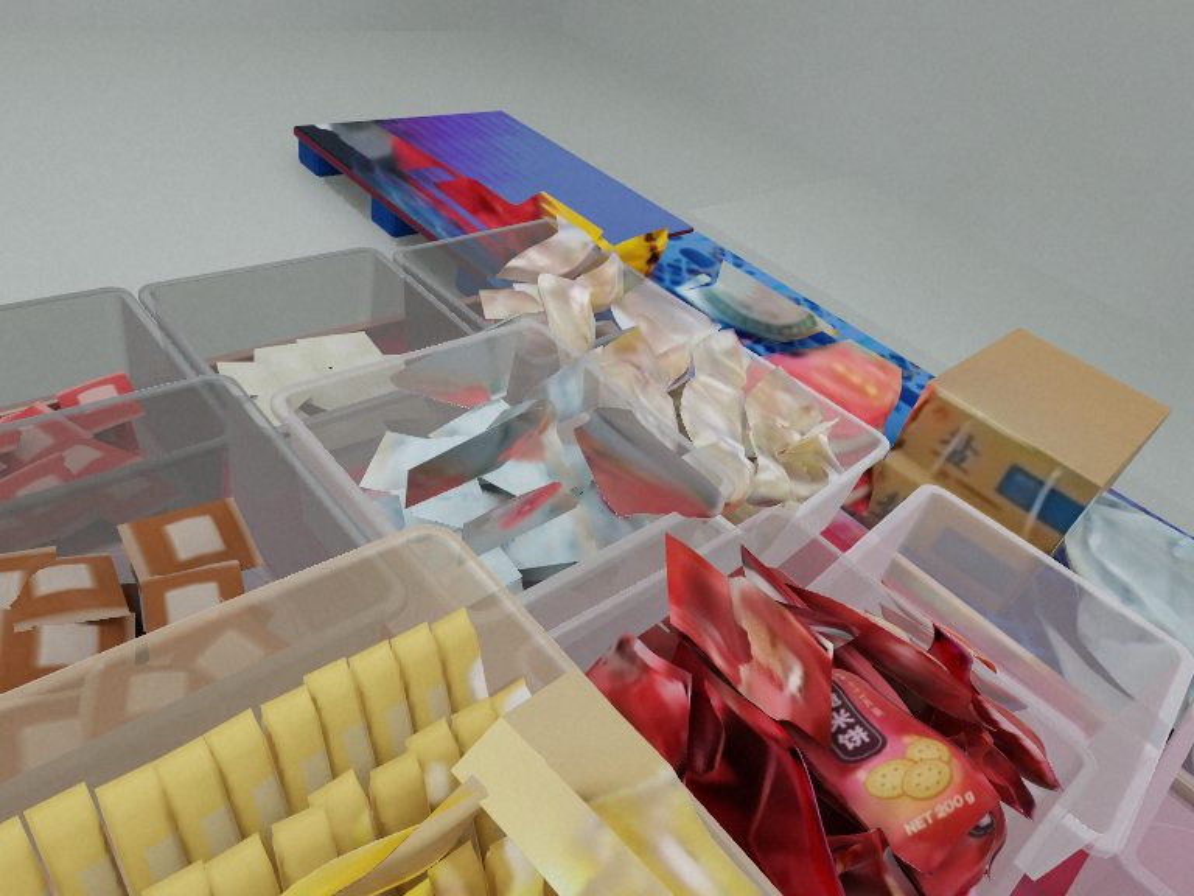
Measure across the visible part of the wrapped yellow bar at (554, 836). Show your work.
Real size ≈ 3.4 cm
Opposite edges: (530, 860), (587, 805)
Size in the image = √((587 - 530)² + (860 - 805)²) = 79 px
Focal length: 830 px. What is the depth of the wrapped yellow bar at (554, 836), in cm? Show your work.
Depth = focal length × real size / size in the image = 830 × 3.4 / 79 = 35.7 cm
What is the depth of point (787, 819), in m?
0.43
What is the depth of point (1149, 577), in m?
1.62
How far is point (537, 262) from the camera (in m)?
1.13
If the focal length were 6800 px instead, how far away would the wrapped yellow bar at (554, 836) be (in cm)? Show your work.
Depth = focal length × real size / size in the image = 6800 × 3.4 / 79 = 292.7 cm
